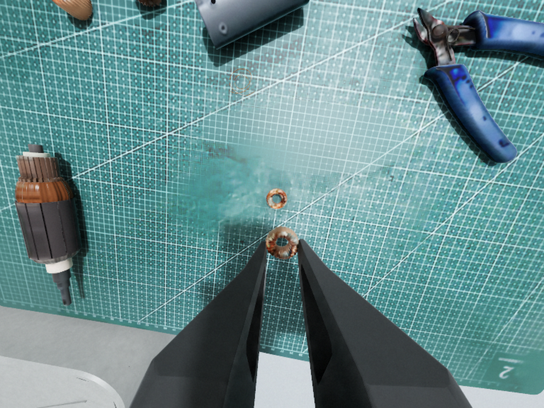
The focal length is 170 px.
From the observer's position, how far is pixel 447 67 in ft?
0.363

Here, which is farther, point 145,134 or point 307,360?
point 307,360

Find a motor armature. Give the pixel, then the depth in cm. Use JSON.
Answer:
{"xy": [45, 208], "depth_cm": 13.1}

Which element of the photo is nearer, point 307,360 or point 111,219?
point 111,219

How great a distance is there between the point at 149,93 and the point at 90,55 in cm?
5.0

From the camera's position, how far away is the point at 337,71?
12.3 centimetres

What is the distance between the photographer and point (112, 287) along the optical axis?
0.573 feet

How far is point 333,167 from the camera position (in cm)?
13.8

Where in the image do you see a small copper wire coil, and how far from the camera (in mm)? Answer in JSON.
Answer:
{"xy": [272, 203], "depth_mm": 140}

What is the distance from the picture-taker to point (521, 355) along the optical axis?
0.553 feet

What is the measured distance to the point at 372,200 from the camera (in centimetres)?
14.2

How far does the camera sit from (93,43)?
0.411ft

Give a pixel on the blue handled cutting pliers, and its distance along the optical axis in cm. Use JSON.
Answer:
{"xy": [459, 97], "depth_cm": 11.4}

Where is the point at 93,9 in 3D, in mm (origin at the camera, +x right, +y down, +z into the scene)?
(-128, -140, 120)

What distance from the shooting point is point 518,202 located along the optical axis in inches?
5.40

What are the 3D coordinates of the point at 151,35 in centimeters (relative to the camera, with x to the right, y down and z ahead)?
(-8.9, -12.4, 12.3)

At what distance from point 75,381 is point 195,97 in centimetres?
30.7

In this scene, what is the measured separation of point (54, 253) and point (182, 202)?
11.0cm

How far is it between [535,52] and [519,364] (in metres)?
0.282
